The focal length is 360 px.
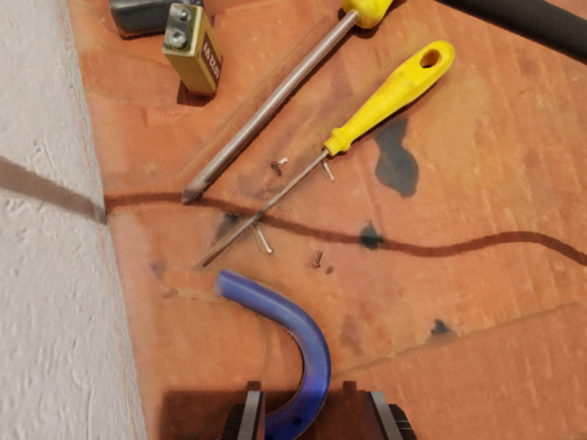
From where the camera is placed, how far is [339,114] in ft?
0.690

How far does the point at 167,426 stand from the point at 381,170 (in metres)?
0.185

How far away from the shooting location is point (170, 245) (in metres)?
0.205

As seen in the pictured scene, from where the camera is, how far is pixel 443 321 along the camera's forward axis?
7.92 inches

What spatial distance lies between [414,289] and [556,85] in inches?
5.74

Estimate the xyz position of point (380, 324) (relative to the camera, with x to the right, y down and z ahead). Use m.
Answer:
(0.048, 0.058, 0.201)

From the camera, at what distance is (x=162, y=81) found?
0.212 m

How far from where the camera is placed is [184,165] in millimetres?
208

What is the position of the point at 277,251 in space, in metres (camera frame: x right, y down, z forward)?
(-0.009, 0.018, 0.204)

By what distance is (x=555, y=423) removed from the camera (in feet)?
0.646

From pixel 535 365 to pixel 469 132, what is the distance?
135 millimetres

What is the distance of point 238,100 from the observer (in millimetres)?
211

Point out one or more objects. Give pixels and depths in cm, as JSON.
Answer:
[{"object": "large yellow screwdriver", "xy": [363, 11], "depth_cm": 19.5}]

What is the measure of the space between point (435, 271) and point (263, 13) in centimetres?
18.1

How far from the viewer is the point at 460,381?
19.9 cm
